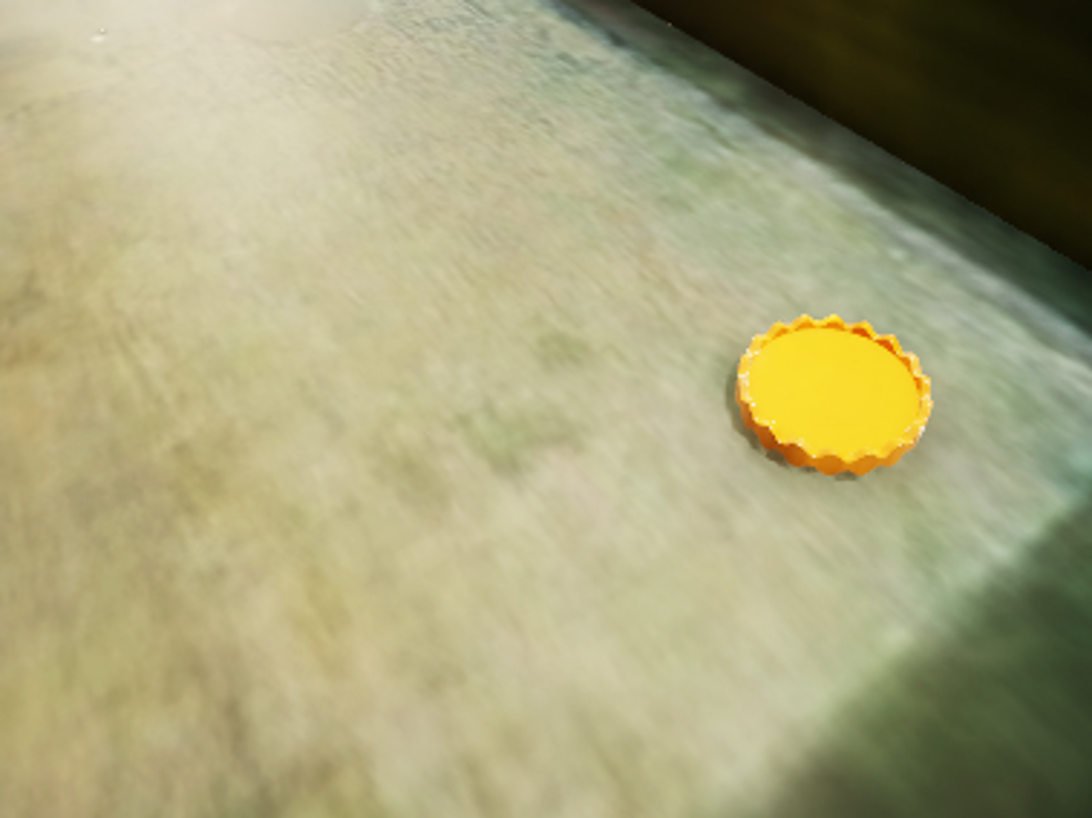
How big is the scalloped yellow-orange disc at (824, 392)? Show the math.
True size ≈ 3.2 cm
Edge pixels: (737, 371), (927, 418)
Size in the image = √((927 − 737)² + (418 − 371)²) = 196 px
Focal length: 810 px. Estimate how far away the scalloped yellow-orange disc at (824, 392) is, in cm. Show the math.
Depth = focal length × true size ÷ size in the image = 810 × 3.2 ÷ 196 = 13.2 cm
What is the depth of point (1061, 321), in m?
0.152
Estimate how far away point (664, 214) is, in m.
0.177
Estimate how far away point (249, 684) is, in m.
0.110
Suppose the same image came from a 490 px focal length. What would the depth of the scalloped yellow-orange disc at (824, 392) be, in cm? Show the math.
Depth = focal length × true size ÷ size in the image = 490 × 3.2 ÷ 196 = 8.0 cm
